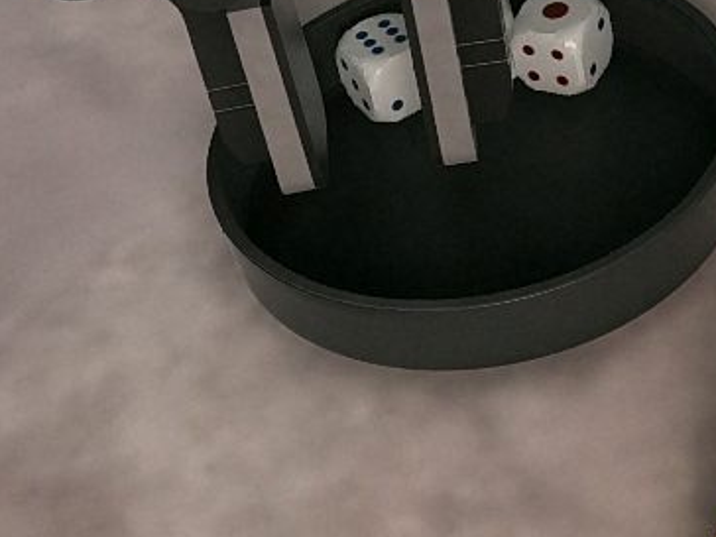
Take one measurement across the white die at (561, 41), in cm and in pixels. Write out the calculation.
Physical span ≈ 1.7 cm
Opposite edges: (509, 41), (613, 41)
Apparent span = 613 − 509 = 104 px
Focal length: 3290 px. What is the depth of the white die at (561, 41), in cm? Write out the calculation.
Distance from the camera = focal length × physical span ÷ apparent span = 3290 × 1.7 ÷ 104 = 53.8 cm
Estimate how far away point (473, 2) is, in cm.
47.9
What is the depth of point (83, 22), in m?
0.560
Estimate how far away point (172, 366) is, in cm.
48.6
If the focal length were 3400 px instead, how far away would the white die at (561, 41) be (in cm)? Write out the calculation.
Distance from the camera = focal length × physical span ÷ apparent span = 3400 × 1.7 ÷ 104 = 55.6 cm
